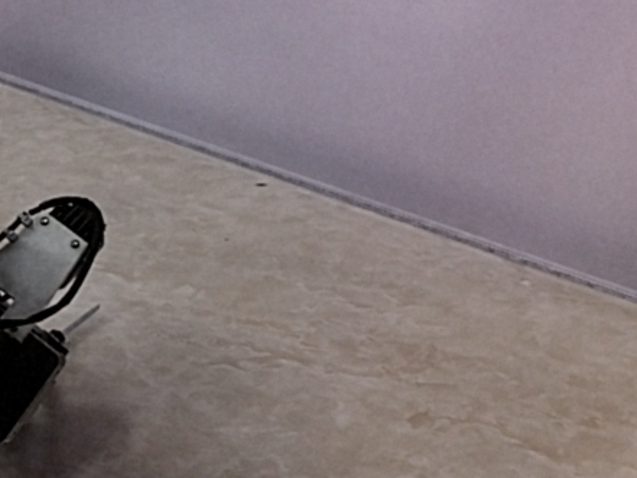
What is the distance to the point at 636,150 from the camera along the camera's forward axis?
3.597 feet

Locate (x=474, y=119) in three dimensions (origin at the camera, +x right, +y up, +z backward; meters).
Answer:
(0.127, 0.097, -1.161)

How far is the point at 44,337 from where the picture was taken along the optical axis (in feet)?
2.773

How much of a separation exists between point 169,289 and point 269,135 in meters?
0.276

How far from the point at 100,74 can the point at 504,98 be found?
425 mm

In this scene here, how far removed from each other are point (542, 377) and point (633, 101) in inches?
9.34

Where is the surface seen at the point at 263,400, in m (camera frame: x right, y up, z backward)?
(-0.036, -0.107, -0.931)

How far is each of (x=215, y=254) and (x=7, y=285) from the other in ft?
0.947

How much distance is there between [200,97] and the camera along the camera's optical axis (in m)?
1.306

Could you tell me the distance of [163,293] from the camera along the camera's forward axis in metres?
1.039

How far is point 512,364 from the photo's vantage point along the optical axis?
3.263ft

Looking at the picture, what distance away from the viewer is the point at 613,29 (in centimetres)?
107.0

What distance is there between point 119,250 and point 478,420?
1.062ft

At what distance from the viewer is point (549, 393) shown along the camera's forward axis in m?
0.967

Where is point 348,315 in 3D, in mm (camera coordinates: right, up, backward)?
(22, -56, -1034)

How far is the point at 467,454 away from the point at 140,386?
0.718ft

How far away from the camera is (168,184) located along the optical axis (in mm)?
1196

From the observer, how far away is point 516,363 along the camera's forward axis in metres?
0.997
